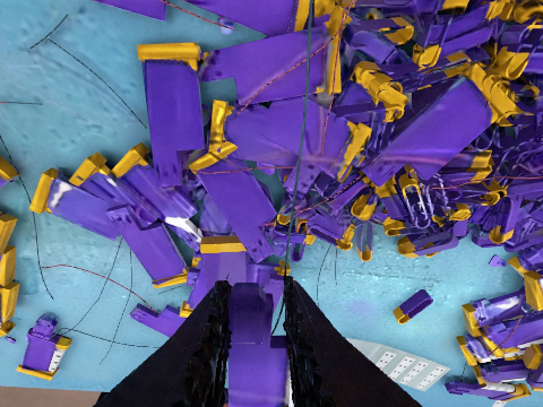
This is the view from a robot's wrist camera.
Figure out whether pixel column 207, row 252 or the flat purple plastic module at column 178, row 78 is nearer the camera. The flat purple plastic module at column 178, row 78.
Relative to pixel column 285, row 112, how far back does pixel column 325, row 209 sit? 4 centimetres.
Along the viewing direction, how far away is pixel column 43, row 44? 16 centimetres.
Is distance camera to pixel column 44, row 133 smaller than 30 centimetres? Yes.
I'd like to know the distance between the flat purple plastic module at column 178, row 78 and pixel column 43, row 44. 9 centimetres.
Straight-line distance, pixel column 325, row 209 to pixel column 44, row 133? 21 centimetres.
